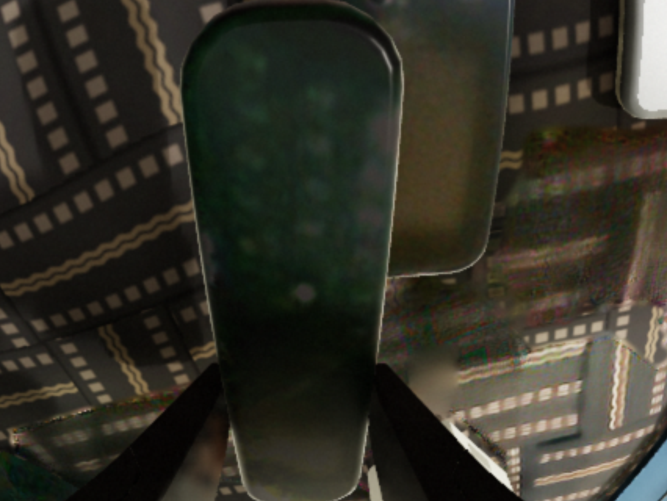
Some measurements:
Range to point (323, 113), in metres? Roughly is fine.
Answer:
0.07 metres
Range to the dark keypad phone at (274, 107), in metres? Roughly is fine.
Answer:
0.07 metres
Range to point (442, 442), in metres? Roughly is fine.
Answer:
0.08 metres
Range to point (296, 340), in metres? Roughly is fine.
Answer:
0.09 metres
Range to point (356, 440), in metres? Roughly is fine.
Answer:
0.12 metres
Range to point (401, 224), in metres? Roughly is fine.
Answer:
0.14 metres
